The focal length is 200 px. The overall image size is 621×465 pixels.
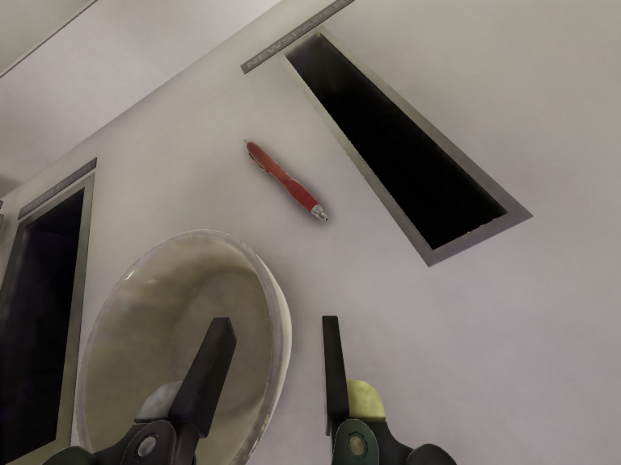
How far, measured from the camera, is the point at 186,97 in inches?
12.25

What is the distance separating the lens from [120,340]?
0.135 meters

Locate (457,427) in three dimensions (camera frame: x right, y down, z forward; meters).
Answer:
(0.078, 0.104, 0.109)

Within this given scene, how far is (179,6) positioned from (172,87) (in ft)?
0.335

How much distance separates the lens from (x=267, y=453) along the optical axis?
0.130m

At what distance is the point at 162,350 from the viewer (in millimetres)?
151

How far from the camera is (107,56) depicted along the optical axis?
11.83 inches

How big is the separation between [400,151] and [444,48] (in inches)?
3.77

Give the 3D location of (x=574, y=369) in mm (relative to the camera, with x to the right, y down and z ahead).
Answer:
(134, 69, 103)

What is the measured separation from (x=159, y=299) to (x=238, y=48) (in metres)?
0.369

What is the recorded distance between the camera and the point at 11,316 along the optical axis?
0.271 meters

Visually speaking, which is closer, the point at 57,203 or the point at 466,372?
the point at 466,372

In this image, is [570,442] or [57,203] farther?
[57,203]

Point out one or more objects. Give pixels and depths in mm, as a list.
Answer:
- red pen (317,209): 165 mm

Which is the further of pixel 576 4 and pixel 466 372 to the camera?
pixel 576 4

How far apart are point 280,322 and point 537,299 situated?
0.144 meters

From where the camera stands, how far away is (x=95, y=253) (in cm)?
25.0

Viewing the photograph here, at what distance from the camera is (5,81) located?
28.3 centimetres
